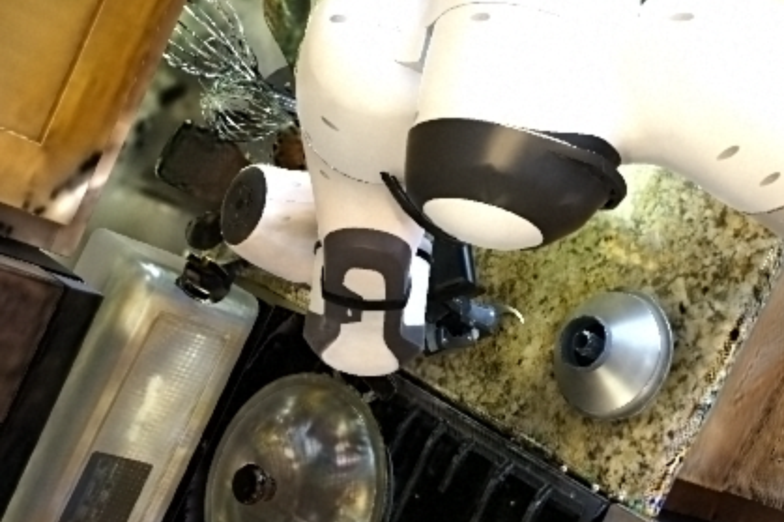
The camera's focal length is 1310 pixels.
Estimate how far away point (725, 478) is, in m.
1.44
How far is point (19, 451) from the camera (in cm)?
109.0
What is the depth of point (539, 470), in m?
1.36
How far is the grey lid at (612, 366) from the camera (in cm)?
134.0
